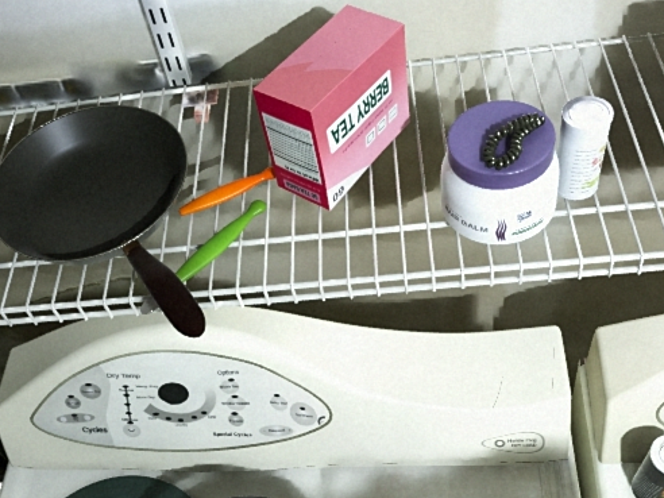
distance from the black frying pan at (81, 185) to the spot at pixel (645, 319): 62.5 centimetres.
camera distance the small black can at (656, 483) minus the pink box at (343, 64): 11.5 centimetres.
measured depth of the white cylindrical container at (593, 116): 71.2 centimetres.
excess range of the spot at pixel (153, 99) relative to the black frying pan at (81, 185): 13.6 centimetres.
